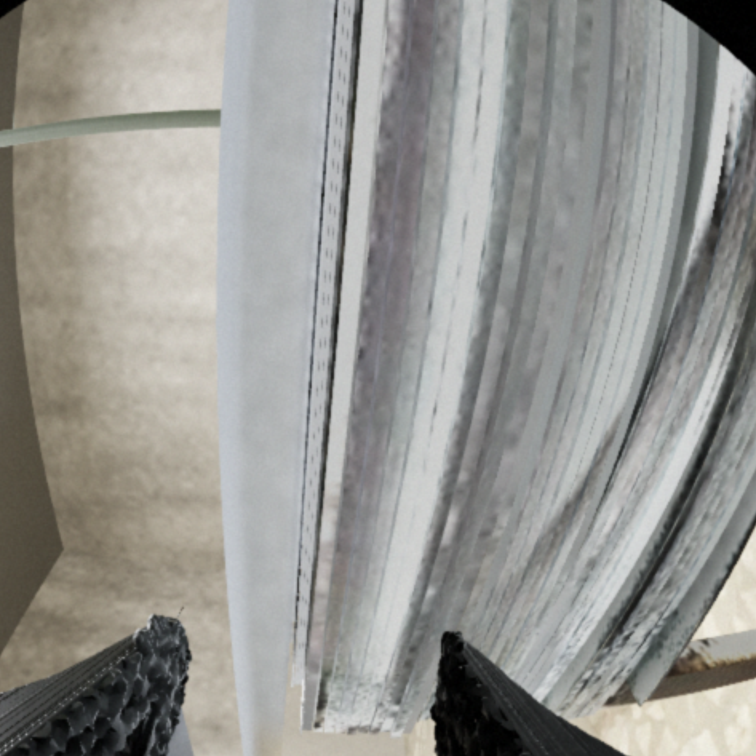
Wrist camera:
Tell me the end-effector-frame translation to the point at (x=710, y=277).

right 102 mm, up 78 mm, forward 40 mm

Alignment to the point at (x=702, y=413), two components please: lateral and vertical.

right 115 mm, up 38 mm

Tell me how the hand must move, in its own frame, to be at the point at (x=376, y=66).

right 12 mm, up 116 mm, forward 29 mm

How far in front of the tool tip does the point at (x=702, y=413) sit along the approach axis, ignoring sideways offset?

50 mm

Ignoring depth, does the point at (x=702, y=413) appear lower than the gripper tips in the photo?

no

